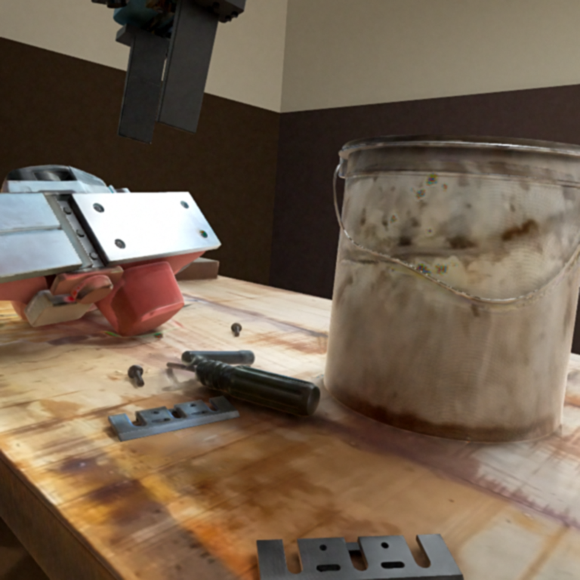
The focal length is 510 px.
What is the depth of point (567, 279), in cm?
34.8
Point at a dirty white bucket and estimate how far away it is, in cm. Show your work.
Position in the image: (407, 306)
Edges: (446, 438), (461, 135)
Size in the image = √((461 − 446)² + (438 − 135)²) = 303 px
True size ≈ 20.0 cm
Distance = focal length × true size ÷ size in the image = 510 × 20.0 ÷ 303 = 33.7 cm
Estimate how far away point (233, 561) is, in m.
0.21
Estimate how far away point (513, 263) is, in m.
0.33
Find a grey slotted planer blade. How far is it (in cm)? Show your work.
Position in the image: (155, 417)
Edges: (113, 429), (234, 407)
Size in the image = √((234 − 113)² + (429 − 407)²) = 123 px
True size ≈ 8.4 cm
Distance = focal length × true size ÷ size in the image = 510 × 8.4 ÷ 123 = 34.8 cm
